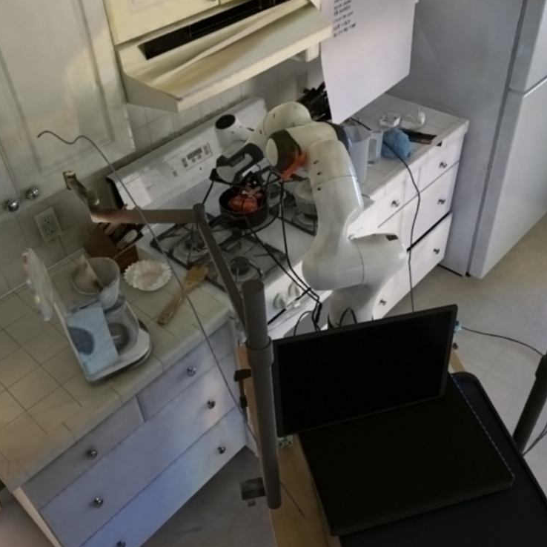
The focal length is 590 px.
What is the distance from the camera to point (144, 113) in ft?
6.773

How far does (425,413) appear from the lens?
124.5cm

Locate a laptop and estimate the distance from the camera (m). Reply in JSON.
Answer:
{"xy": [383, 373], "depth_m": 1.175}

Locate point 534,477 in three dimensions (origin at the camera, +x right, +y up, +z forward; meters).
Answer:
(0.515, -0.403, 1.170)

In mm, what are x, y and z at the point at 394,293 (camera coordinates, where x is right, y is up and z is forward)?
(593, -100, 2888)

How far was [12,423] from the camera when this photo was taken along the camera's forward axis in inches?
62.65

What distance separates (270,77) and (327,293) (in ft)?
3.152

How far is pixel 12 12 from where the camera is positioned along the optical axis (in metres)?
1.291

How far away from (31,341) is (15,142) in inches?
25.95

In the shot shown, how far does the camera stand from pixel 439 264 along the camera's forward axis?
3308 mm

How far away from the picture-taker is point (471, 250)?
3.065 meters

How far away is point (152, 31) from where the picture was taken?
5.285 ft

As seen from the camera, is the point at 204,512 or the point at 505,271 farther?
the point at 505,271

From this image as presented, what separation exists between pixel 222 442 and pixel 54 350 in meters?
0.789

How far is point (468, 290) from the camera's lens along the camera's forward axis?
10.375 feet

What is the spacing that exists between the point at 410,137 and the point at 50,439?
1879mm

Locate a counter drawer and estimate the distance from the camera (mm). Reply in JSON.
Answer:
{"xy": [173, 493], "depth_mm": 2138}

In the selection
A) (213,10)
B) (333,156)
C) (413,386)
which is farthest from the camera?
(213,10)

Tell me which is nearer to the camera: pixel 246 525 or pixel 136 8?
pixel 136 8
